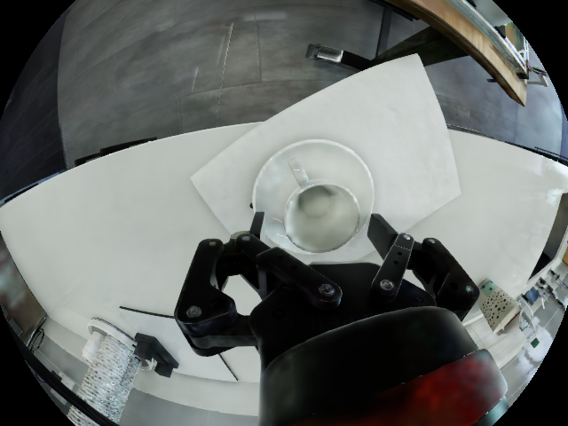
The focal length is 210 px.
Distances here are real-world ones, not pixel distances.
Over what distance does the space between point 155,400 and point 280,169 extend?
27.56 inches

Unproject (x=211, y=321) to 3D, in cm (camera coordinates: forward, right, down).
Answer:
(6.3, -2.6, 3.9)

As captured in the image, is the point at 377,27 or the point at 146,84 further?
the point at 146,84

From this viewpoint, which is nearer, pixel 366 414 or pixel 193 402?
pixel 366 414

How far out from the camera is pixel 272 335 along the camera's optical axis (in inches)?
2.36

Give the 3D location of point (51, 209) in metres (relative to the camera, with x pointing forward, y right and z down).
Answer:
(0.210, -0.444, -0.006)

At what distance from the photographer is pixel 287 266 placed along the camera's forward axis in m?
0.09

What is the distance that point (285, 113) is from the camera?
0.17 metres

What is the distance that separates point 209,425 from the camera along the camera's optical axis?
295 millimetres

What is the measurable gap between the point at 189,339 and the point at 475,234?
399 millimetres

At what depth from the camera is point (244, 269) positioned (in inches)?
4.49

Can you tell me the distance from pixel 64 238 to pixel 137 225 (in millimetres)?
241

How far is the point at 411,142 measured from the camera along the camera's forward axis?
0.18m

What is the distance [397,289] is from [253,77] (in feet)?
3.52

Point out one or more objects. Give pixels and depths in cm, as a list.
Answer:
- patterned paper cup (492,304): 23.6 cm
- white cup (322,205): 20.1 cm

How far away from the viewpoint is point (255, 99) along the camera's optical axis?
0.91m

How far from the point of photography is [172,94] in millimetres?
867
